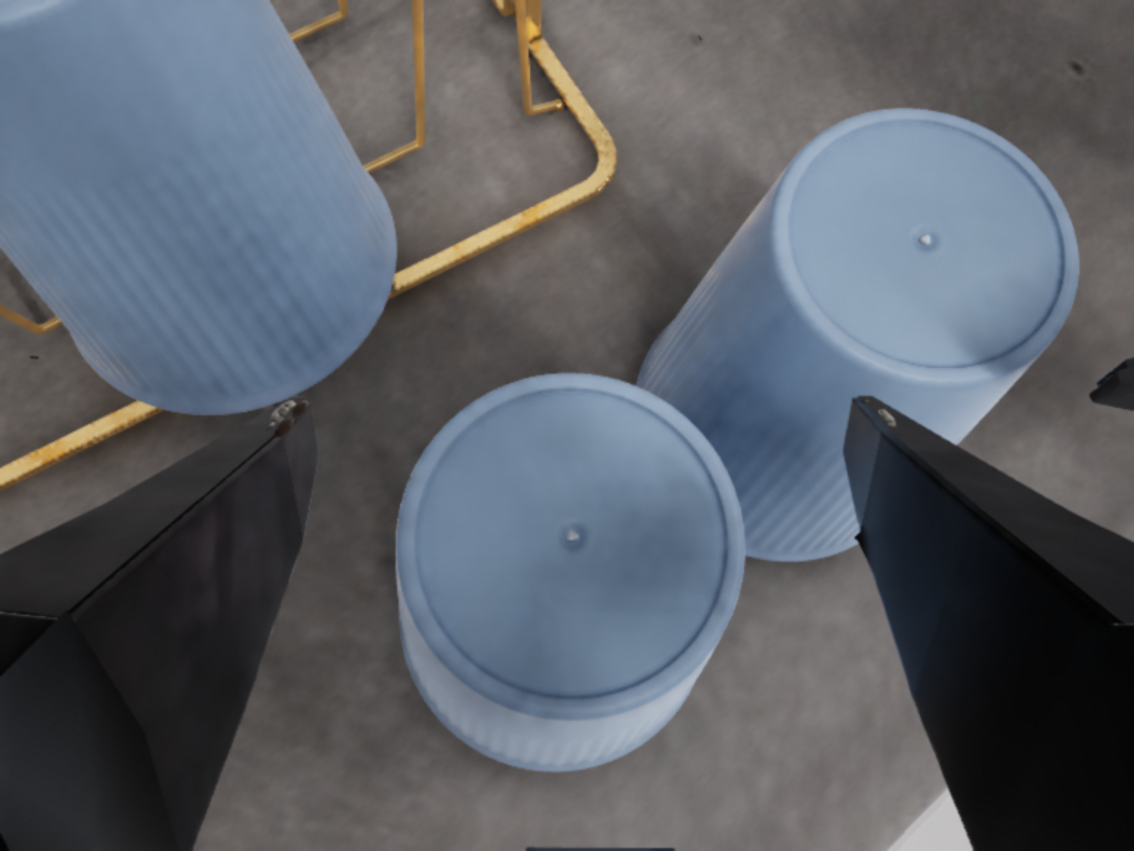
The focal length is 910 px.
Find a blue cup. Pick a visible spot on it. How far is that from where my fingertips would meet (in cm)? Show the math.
Where the fingertips would meet: at (582, 435), depth ≈ 13.1 cm
Blue cup: at (558, 625), depth ≈ 14.2 cm
Forward = object depth − fingertip depth = 14.2 − 13.1 = 1.1 cm
Right of the fingertips ≈ -0.3 cm
Down from the fingertips ≈ 3.0 cm
Total distance = √(forward² + right² + down²) = √(1.1² + (-0.3)² + 3.0²) = 3.2 cm
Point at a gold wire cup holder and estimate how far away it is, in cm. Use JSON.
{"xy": [532, 34], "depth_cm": 29.3}
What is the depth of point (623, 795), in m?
0.234
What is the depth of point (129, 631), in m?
0.083
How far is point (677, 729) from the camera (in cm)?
24.0
